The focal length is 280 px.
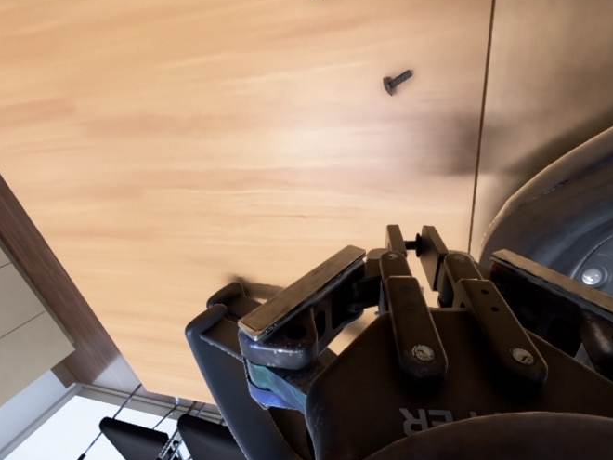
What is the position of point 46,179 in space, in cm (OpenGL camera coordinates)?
(-32.2, 6.4, -43.7)

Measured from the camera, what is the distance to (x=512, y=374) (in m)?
0.060

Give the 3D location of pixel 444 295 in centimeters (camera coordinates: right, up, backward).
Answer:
(6.5, -3.1, -12.0)

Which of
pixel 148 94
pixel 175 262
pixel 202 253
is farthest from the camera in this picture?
pixel 175 262

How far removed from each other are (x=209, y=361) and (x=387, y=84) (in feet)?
1.111

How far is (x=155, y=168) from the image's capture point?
0.357 m

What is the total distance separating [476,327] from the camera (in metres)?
0.078

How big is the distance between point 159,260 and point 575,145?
484mm

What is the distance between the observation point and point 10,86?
0.381 m

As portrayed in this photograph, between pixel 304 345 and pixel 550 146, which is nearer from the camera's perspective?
pixel 304 345

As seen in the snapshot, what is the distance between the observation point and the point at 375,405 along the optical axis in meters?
0.064

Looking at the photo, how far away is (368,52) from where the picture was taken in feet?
0.708

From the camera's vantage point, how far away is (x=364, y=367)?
0.240 feet

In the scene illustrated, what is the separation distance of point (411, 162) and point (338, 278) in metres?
0.173

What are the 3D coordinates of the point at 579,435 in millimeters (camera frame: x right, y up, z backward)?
(35, -26, -30)

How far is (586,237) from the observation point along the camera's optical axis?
13.3 cm

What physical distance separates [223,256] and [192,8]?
251 mm

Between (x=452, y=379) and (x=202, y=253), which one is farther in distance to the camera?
(x=202, y=253)

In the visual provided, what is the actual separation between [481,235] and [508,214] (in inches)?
2.82

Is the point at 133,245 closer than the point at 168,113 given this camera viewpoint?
No

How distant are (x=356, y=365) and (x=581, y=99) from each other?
0.246m

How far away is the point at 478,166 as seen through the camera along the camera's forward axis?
21.7 cm

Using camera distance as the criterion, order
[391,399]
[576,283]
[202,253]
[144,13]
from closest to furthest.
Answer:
[391,399]
[576,283]
[144,13]
[202,253]
